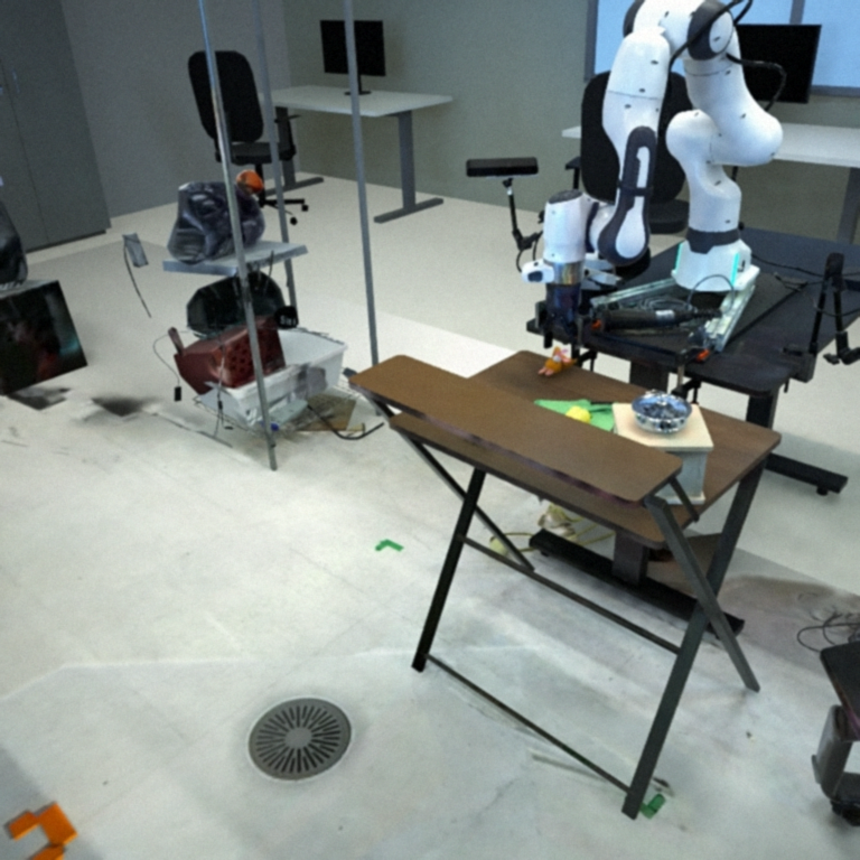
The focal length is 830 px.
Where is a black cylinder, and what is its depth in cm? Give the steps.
Position in the image: (611, 321)
Endpoints: (600, 321), (722, 313)
Size in pixels = √((722 - 600)² + (321 - 313)²) = 122 px
True size ≈ 26.6 cm
Depth = focal length × true size / size in pixels = 830 × 26.6 / 122 = 181.0 cm
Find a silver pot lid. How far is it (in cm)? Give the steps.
Position in the image: (672, 409)
Endpoints: (632, 407), (691, 407)
Size in pixels = 691 - 632 = 59 px
True size ≈ 9.7 cm
Depth = focal length × true size / size in pixels = 830 × 9.7 / 59 = 136.5 cm
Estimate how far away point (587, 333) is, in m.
1.761
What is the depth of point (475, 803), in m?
1.721
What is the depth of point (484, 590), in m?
2.305
